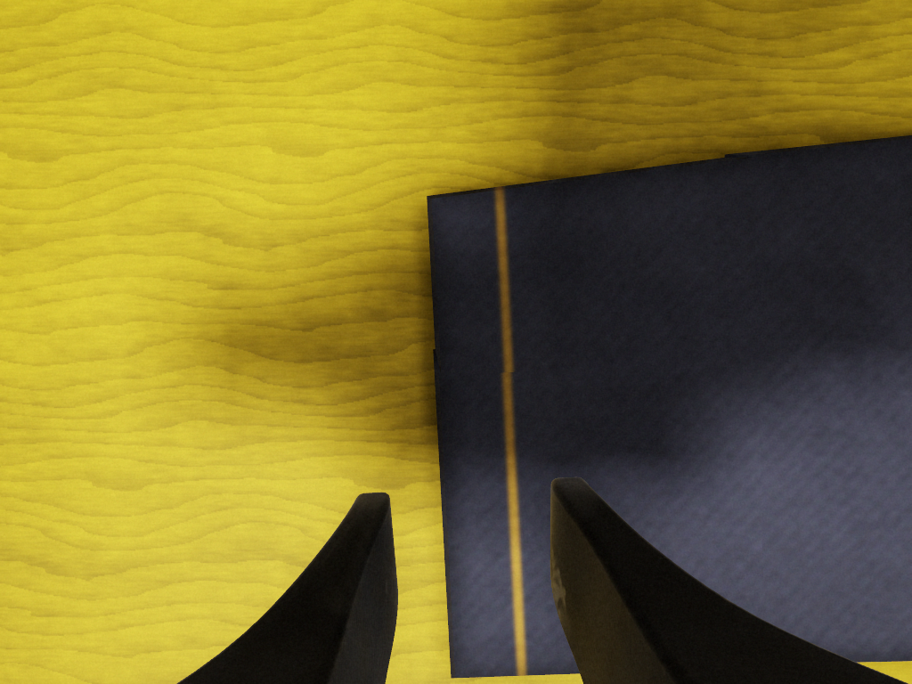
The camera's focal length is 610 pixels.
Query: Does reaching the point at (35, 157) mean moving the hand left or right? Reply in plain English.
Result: To grasp the point at (35, 157), the jaws have to slide left.
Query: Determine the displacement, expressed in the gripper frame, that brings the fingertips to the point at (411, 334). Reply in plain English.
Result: Measured from the fingertips in the gripper frame, the point at (411, 334) lies 0.5 in left, 0.9 in up and 1.6 in forward.
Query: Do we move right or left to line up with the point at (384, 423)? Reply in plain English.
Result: Compared with the jaws, the point at (384, 423) is off to the left.
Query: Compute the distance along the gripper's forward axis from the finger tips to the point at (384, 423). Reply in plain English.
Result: Only counting the approach direction, the point at (384, 423) is forward of the fingertip plane by 1.3 in.
